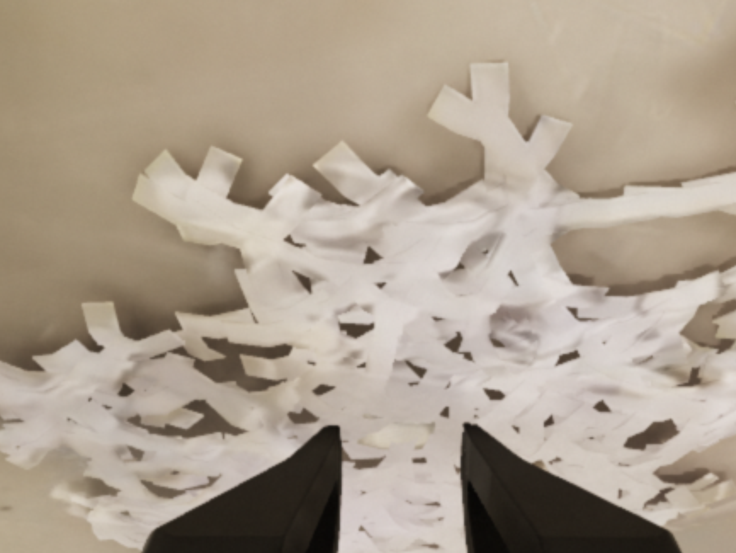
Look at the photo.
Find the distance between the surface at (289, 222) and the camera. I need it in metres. 0.138 metres
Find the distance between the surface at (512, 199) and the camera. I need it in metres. 0.135 metres
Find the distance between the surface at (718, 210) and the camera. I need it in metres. 0.137 metres
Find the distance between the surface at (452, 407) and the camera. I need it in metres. 0.174 metres
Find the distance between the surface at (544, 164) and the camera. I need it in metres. 0.132 metres
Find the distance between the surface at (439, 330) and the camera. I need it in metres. 0.158 metres
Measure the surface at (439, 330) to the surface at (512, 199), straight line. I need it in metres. 0.035 metres
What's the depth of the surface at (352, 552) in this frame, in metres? 0.215 metres
